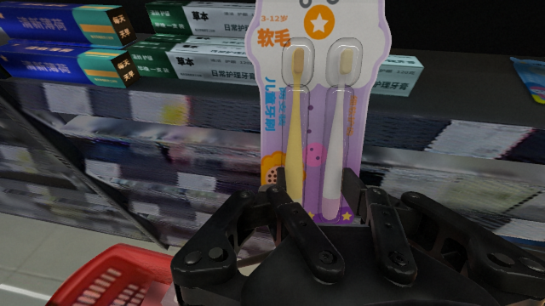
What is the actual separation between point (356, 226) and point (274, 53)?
0.423 feet

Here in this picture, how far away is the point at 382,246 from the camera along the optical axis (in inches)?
2.91

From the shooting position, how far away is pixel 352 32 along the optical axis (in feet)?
0.477

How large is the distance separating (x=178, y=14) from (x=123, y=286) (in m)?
0.795

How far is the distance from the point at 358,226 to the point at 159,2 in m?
0.475

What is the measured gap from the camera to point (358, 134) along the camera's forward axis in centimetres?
16.5

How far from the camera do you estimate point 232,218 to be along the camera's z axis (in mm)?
97

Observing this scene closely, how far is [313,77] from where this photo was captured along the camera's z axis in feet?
0.503

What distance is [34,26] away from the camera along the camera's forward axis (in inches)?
13.26

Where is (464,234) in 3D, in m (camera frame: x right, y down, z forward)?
(0.085, 0.036, 0.087)

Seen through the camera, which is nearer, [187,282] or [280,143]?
[187,282]

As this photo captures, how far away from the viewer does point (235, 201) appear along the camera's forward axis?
0.109 metres

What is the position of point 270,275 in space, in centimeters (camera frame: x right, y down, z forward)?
(-0.1, 4.3, 6.9)

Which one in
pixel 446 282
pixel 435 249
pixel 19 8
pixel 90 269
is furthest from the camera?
pixel 90 269

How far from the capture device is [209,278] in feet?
0.231

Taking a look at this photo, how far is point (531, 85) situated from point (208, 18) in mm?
555

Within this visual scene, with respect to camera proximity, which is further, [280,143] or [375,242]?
[280,143]
